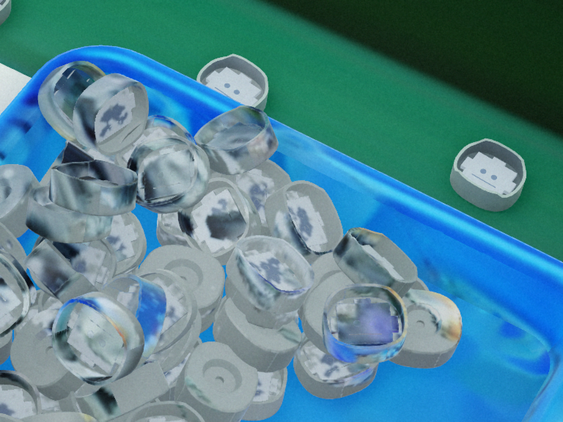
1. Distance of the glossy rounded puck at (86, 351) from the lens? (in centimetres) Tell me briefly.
Roughly 70.6 centimetres.
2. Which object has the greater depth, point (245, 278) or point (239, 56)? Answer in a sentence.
It would be point (239, 56).
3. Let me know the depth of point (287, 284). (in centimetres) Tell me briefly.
Around 75.4 centimetres.
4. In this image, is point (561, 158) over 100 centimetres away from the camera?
no
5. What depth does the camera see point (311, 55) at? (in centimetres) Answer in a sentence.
It's roughly 87.9 centimetres from the lens.
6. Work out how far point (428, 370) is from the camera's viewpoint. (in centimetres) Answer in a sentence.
I'd estimate 77.8 centimetres.
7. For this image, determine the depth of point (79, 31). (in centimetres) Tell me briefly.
Roughly 87.3 centimetres.
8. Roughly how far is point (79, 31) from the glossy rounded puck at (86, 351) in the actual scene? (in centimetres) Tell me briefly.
Best guess: 20.8 centimetres.
